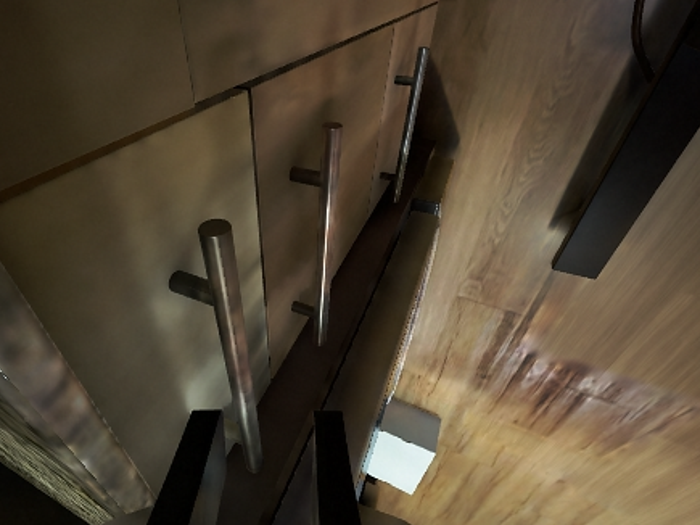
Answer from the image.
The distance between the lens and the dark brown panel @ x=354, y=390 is 34.0 cm.
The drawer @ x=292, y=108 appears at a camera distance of 21.8 cm.
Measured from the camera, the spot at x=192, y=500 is 6.2 cm away.
